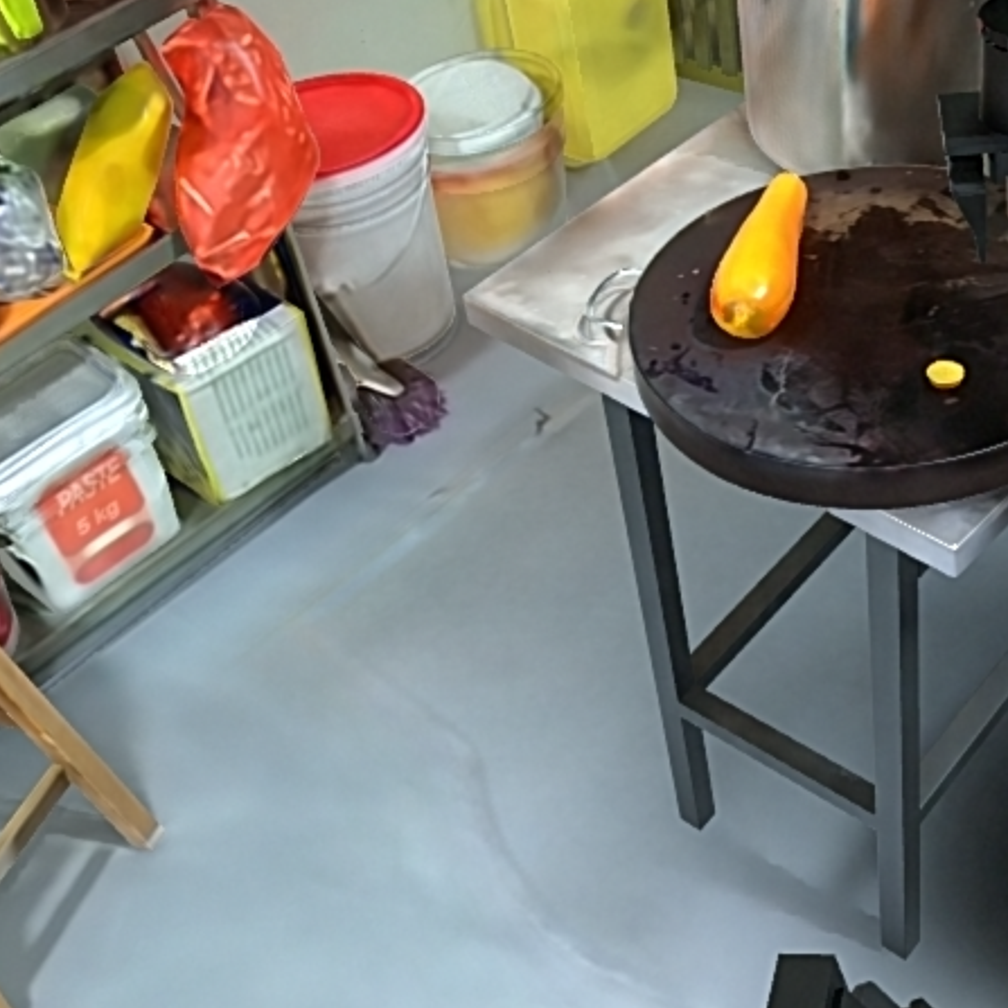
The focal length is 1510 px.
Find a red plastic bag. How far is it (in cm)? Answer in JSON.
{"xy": [235, 222], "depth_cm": 178.3}
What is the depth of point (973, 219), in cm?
92.6
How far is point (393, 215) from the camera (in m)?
2.22
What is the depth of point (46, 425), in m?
1.86
